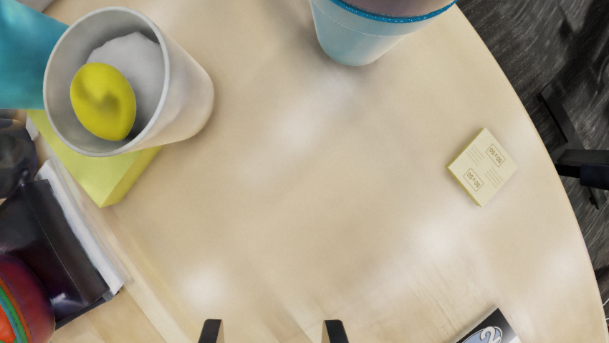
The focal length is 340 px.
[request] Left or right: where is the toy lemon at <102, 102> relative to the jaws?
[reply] left
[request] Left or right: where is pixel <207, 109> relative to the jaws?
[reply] left
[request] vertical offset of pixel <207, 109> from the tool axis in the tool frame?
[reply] 8.4 cm up
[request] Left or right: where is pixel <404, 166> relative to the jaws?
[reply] right
